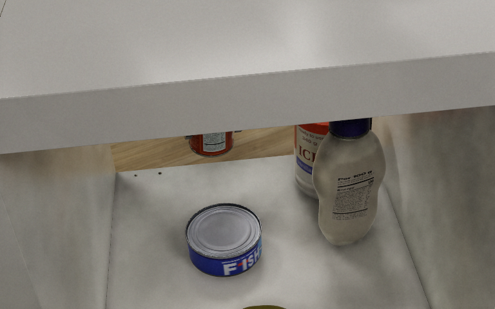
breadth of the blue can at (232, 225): 8 centimetres
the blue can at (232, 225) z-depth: 80 centimetres
